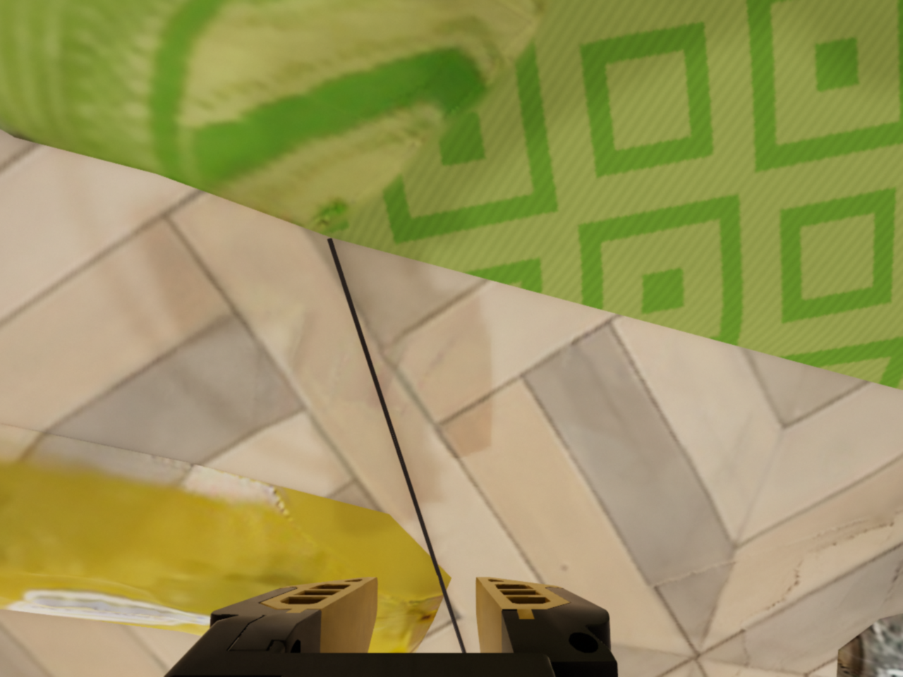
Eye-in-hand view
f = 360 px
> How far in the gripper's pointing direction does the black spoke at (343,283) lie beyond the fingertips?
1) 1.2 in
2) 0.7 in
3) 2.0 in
1
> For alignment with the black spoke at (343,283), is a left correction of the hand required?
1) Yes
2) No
1
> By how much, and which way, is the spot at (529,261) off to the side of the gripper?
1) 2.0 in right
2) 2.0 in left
1
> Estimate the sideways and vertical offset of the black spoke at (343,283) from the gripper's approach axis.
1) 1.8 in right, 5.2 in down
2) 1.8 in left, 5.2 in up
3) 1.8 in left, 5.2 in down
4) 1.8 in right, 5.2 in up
2
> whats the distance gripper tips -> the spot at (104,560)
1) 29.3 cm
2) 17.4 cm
2
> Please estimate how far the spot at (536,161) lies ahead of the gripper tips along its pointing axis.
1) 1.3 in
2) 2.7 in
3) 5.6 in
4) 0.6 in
4
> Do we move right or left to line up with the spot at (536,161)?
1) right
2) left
1
